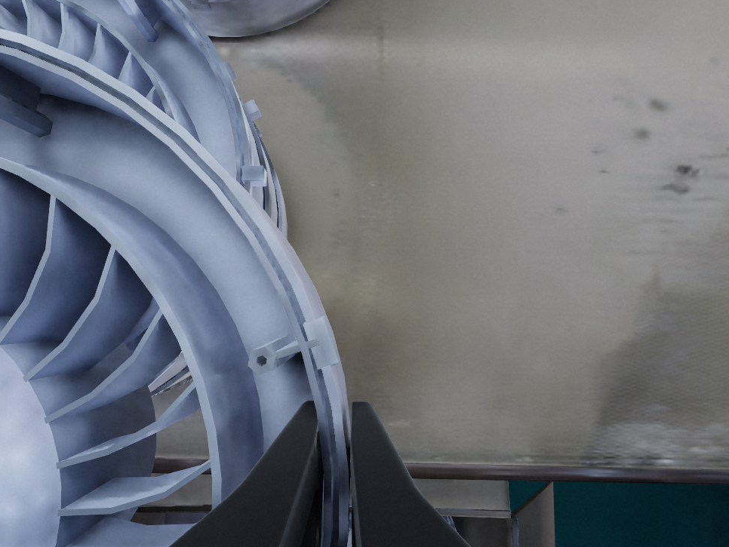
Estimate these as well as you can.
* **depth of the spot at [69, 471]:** 10.0cm
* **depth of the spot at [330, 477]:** 9.6cm
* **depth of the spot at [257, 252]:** 9.7cm
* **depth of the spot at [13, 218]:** 10.4cm
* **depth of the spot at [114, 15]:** 21.3cm
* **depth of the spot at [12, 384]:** 9.8cm
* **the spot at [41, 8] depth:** 19.3cm
